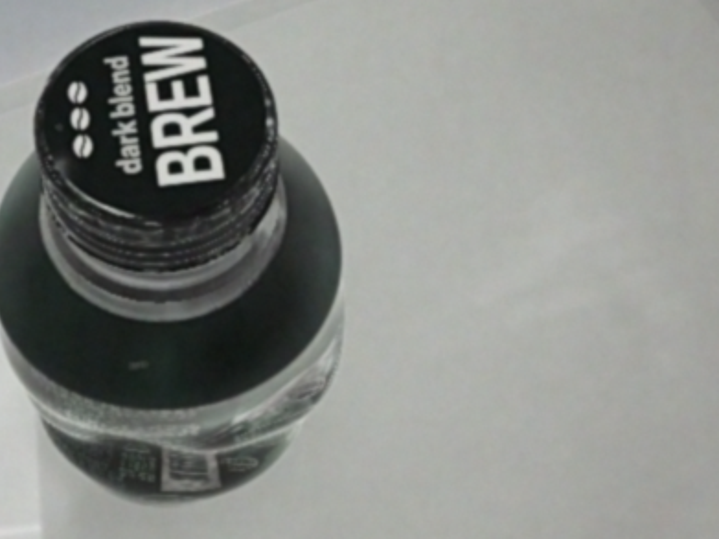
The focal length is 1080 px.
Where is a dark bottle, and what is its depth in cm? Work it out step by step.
Position in the image: (142, 401)
Edge pixels: (0, 336), (345, 313)
Span in pixels = sqrt((345 - 0)**2 + (336 - 313)**2) = 346 px
True span ~ 6.4 cm
Depth = focal length * true span / span in pixels = 1080 * 6.4 / 346 = 20.0 cm
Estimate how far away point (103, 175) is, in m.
0.16
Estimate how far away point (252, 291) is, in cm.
18.4
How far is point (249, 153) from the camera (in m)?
0.16
